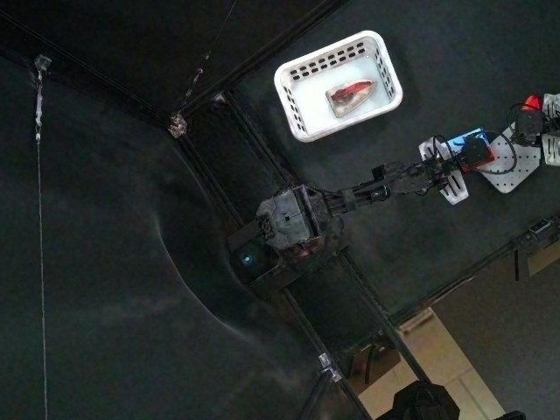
<question>Compute the depth of the iron at pixel column 345, row 96 in camera coordinates.</question>
<answer>1.49 meters.</answer>
<question>What's the straight distance from the spot at pixel column 503, row 228 over to the iron at pixel column 345, row 96?</question>
<answer>0.50 meters.</answer>
<question>How far away does the spot at pixel column 408, row 195 sit from the point where this was shot?</question>
<answer>1.49 meters.</answer>
